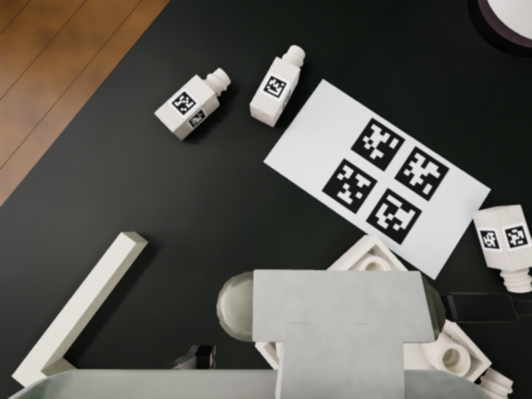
how far ahead along the gripper direction is the white threaded block at column 194, row 111
Give it in meters. Reply in plain English. Counting only the direction the gripper points, the white threaded block at column 194, row 111 is ahead of the jaw tips by 0.092 m.
Determine the left-right offset of the white threaded block at column 194, row 111 from the fingertips. Give it in meters. Reply in plain English. Seen from the wrist camera, the white threaded block at column 194, row 111 is offset from the fingertips by 0.072 m to the left.
Please report the left/right offset of the surface at column 407, row 140 from the gripper. Give it in meters. Reply in plain English. Laterally, the surface at column 407, row 140 lies away from the gripper tips by 0.170 m to the right.
